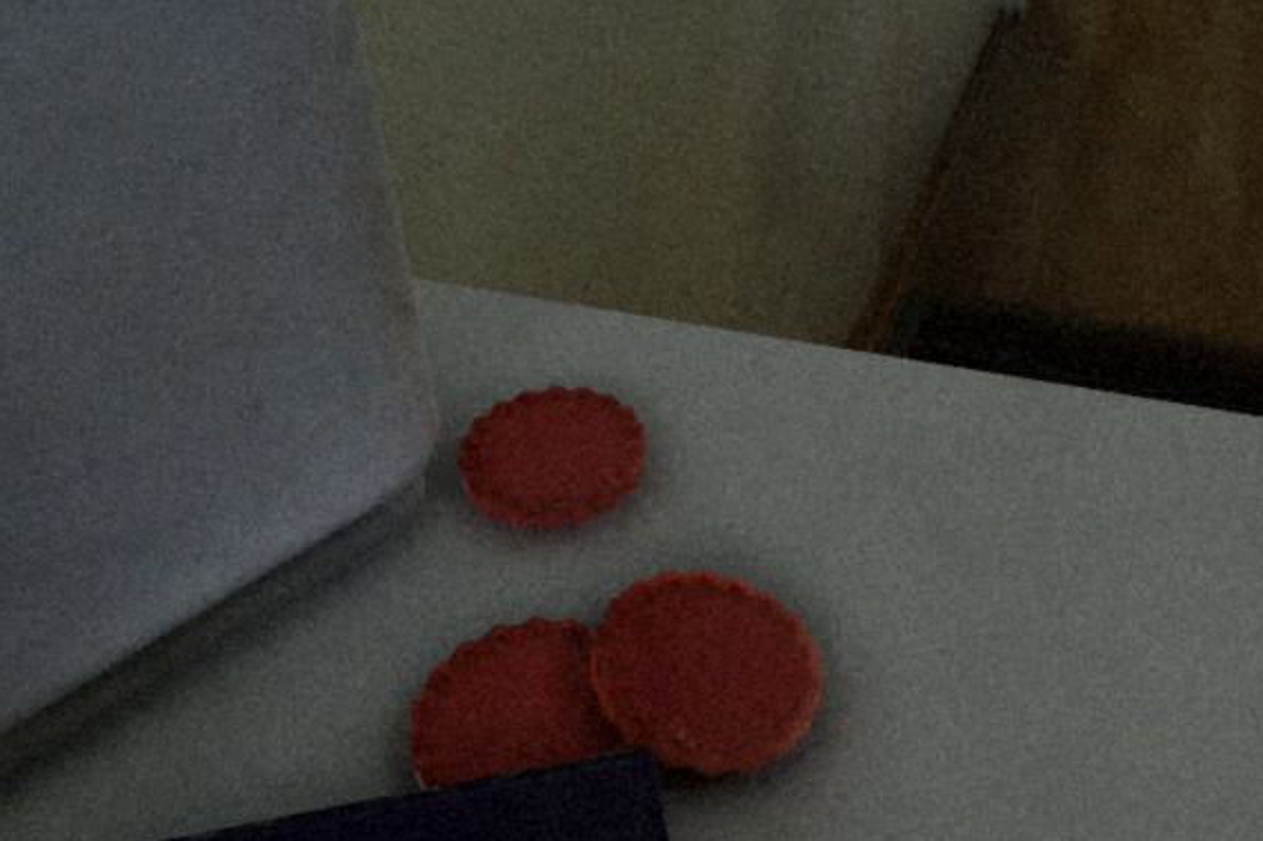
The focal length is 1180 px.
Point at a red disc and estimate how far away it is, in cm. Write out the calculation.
Position in the image: (683, 695)
Opposite edges: (593, 647), (820, 697)
Size in the image = √((820 − 593)² + (697 − 647)²) = 232 px
Real size ≈ 3.2 cm
Depth = focal length × real size / size in the image = 1180 × 3.2 / 232 = 16.3 cm
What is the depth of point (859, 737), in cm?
16.4
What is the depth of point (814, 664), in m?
0.168
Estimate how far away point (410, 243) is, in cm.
43.6
